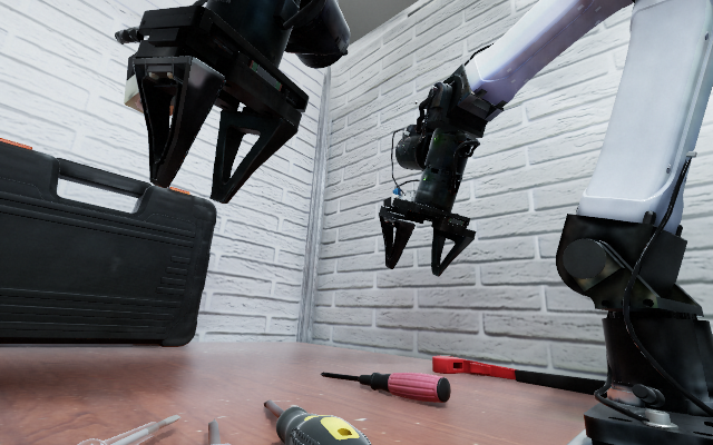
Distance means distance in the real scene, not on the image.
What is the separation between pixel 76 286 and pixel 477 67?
2.113 feet

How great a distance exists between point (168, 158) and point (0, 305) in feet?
1.47

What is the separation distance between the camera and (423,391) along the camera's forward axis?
28.3 cm

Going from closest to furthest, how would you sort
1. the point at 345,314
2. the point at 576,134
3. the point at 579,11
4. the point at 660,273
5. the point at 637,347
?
1. the point at 637,347
2. the point at 660,273
3. the point at 579,11
4. the point at 576,134
5. the point at 345,314

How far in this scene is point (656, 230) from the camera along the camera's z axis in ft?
0.82

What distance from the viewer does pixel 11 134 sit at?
600mm

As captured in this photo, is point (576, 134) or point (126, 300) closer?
point (126, 300)

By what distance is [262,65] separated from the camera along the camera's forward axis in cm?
22.6

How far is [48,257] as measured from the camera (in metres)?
0.49

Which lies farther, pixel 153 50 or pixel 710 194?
pixel 710 194

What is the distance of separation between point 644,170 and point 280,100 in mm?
284

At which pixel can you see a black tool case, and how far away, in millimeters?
[54, 245], 493 millimeters

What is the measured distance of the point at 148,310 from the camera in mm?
561

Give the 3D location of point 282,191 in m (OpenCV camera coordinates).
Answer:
(-0.221, -0.092, 1.018)

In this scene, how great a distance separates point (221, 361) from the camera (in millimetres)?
455

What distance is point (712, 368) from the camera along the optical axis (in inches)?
8.88

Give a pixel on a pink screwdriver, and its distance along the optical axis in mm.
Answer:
[437, 385], 277 mm

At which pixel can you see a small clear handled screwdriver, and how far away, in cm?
(133,438), 14.5 cm

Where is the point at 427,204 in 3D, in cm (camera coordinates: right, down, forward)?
(10.0, -2.6, 48.3)

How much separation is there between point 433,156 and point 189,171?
61.7cm
